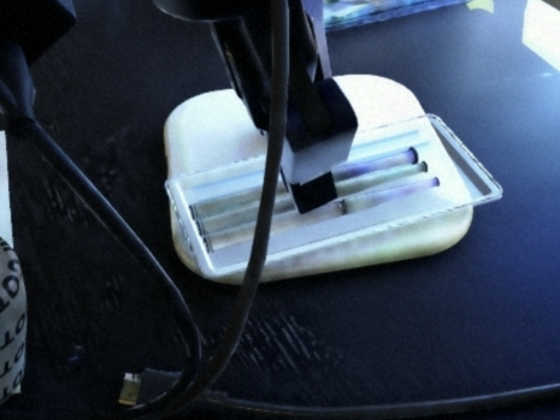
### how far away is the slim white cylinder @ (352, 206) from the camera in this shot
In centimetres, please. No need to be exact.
39cm

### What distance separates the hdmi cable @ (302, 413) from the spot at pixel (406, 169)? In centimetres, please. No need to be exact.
17cm

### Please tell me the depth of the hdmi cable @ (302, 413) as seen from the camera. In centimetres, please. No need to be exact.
31cm

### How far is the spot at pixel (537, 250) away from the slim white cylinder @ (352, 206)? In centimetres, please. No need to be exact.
11cm

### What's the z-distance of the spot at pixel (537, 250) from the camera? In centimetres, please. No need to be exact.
39cm

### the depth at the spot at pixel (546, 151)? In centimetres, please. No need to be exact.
45cm

